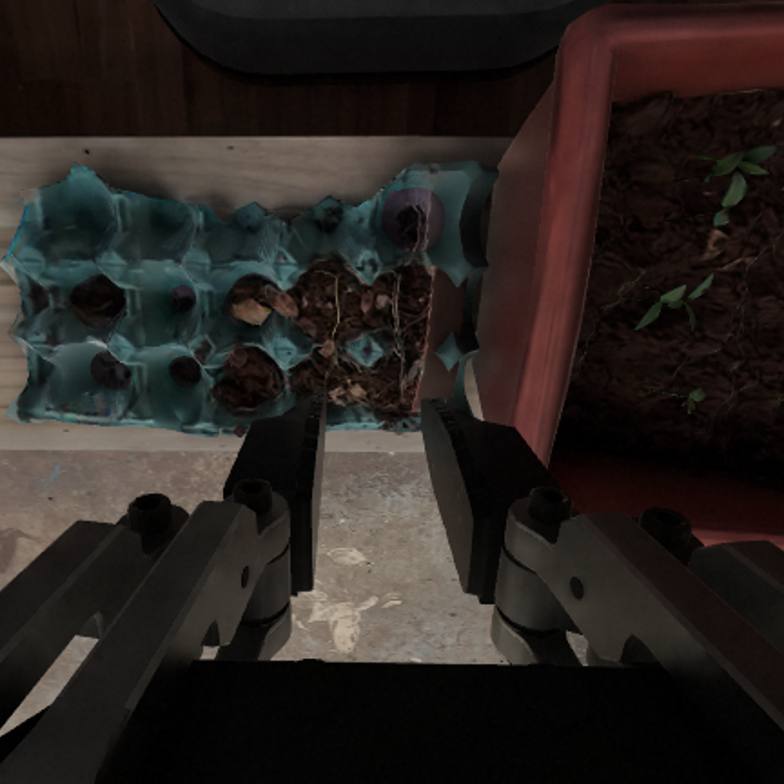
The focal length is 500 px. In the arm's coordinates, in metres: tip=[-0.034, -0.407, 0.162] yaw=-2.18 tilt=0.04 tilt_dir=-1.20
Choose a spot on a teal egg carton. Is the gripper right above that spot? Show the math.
Teal egg carton: pixel (155, 296)
Going straight down, the gripper lands at: (352, 307)
Offset right in the picture ≈ -0.126 m
Offset up in the picture ≈ 0.001 m
Picture right, in the arm's axes = (cos(yaw), sin(yaw)) = (cos(-2.18), sin(-2.18)) = (-0.572, -0.820)
Picture up, in the arm's axes = (-sin(yaw), cos(yaw)) = (0.820, -0.572)
Move = offset right × picture right + offset up × picture up = -0.126 × (-0.572, -0.820) + 0.001 × (0.820, -0.572) = (0.073, 0.103) m
Target = tip + move = (-0.034, -0.407) + (0.073, 0.103) = (0.039, -0.304) m
Distance to move = √(0.073² + 0.103²) = 0.126 m
Lined up (within 0.02 m)? 0.126 ≥ 0.02, so no
